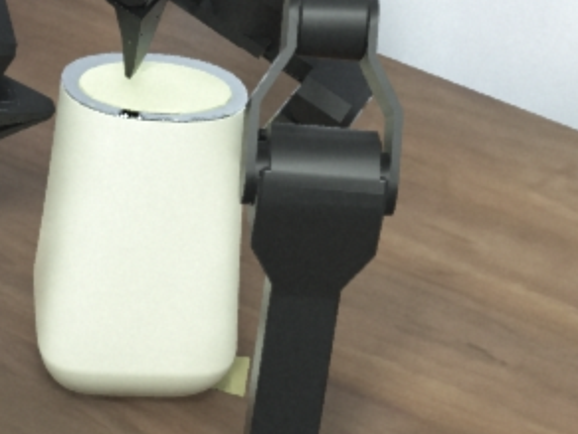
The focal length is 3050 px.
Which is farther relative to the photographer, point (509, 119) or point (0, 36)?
point (509, 119)

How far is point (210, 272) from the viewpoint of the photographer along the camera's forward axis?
1.97m

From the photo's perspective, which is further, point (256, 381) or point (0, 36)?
point (0, 36)

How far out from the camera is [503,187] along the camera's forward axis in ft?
7.46

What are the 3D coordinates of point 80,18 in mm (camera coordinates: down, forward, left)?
(-154, 2380, 162)

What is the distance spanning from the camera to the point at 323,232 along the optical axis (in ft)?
5.38

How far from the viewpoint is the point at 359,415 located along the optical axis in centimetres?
204.5

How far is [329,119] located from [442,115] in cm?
46.6

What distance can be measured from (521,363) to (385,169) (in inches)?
19.68

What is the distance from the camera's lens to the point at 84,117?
6.323 feet

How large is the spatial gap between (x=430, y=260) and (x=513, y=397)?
153 mm

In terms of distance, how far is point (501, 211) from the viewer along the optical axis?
225.0 centimetres

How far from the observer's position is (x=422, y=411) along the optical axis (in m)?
2.06

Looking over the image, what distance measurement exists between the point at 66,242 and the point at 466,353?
0.32m

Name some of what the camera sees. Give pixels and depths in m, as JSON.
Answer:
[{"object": "white bin", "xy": [145, 320], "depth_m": 1.974}]

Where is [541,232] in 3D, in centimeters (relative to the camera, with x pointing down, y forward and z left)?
(1.2, 223.5, -18.5)

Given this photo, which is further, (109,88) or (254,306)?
(254,306)

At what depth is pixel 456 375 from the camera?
2.09 metres
